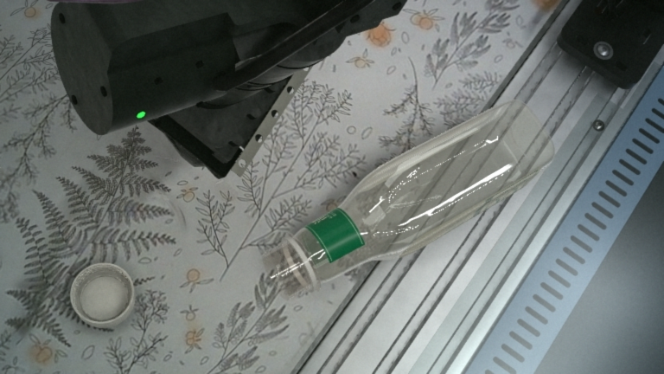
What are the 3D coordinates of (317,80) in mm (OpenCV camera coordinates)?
(-11, -79, 677)

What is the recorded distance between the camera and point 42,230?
611mm

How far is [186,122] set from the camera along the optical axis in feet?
1.593

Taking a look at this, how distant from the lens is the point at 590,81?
70.8 cm

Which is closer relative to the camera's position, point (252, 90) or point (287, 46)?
point (287, 46)

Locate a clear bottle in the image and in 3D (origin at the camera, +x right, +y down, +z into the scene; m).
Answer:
(433, 179), at (0.067, -0.005, 0.592)

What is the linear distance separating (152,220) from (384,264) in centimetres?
16.4

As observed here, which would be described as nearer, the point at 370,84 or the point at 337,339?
the point at 337,339

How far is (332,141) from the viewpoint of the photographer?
661mm

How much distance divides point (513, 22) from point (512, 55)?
3.1cm

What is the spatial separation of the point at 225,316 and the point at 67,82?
25.3 cm

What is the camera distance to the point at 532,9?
72.4cm

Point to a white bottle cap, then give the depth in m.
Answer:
[108,282], 0.602 m

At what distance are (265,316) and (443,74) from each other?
23.2 centimetres

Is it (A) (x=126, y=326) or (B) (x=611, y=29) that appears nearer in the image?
(A) (x=126, y=326)

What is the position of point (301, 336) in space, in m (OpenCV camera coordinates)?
(-0.021, 0.100, 0.607)

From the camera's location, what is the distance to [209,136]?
489 mm

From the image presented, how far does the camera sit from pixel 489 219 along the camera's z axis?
66.6cm

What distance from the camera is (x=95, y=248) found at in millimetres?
611
